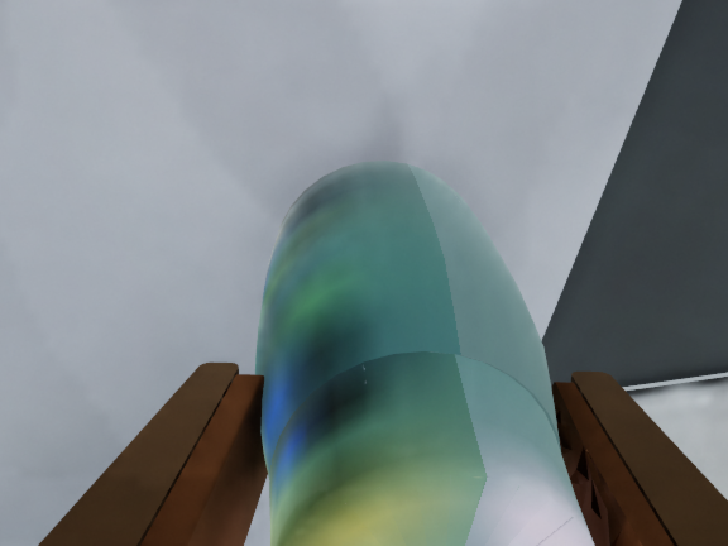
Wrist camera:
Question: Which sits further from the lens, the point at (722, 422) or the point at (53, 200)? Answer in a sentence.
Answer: Seen from the camera, of the point at (53, 200) and the point at (722, 422) the further one is the point at (722, 422).

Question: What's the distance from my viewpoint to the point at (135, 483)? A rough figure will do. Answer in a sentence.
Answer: The z-distance from the camera to the point at (135, 483) is 4 centimetres.

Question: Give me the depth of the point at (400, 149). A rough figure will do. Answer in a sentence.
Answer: The point at (400, 149) lies at roughly 13 centimetres from the camera.

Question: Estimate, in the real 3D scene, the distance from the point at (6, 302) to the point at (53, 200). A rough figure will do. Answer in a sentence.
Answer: The 3D distance between the point at (6, 302) and the point at (53, 200) comes to 3 centimetres.

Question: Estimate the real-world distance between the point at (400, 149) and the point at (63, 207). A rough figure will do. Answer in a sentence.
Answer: Measured in 3D, the distance from the point at (400, 149) to the point at (63, 207) is 8 centimetres.

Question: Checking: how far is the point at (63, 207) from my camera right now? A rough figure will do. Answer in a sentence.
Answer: The camera is separated from the point at (63, 207) by 14 centimetres.

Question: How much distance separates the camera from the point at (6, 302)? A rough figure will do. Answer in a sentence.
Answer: The estimated depth of the point at (6, 302) from the camera is 14 centimetres.

